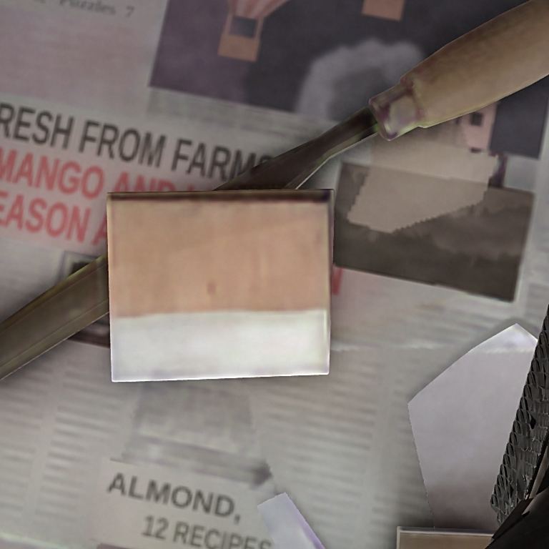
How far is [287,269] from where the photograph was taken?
7.90 inches

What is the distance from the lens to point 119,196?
0.198 meters

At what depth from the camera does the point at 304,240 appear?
0.201 m

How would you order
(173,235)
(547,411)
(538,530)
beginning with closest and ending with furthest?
(538,530)
(547,411)
(173,235)

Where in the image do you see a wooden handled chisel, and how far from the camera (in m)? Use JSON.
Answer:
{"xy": [462, 63], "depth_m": 0.202}

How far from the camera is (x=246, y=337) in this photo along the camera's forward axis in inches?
7.89

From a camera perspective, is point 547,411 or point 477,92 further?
point 477,92

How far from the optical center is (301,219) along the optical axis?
7.89 inches

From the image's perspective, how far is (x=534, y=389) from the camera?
109mm

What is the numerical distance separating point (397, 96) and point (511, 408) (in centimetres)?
11.6

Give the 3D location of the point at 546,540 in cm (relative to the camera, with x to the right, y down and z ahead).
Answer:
(2.6, 2.6, 6.1)

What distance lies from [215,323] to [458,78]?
112 mm

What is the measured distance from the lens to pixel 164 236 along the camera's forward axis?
0.652 feet

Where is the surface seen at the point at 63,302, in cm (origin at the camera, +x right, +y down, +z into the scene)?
(-7.4, 1.0, 21.8)

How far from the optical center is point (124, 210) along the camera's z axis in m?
0.198

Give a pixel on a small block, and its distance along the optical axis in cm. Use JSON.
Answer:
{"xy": [247, 286], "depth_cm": 20.0}

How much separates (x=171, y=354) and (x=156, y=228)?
41 mm

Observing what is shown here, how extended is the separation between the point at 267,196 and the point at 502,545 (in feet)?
0.491

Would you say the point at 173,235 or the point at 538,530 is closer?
the point at 538,530
